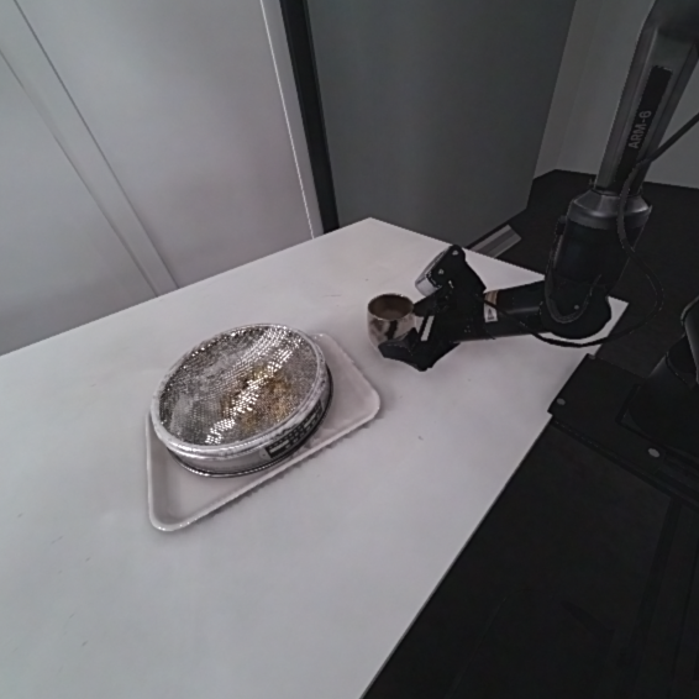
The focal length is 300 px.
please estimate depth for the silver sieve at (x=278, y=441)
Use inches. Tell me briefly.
Around 13.4 in.
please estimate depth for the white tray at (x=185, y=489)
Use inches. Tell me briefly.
Around 14.1 in.
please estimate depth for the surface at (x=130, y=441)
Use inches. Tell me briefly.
Around 16.5 in.
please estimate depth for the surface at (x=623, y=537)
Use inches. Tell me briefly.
Around 32.3 in.
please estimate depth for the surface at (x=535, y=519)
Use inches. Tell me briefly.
Around 35.5 in.
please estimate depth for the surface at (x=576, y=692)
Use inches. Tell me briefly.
Around 21.3 in.
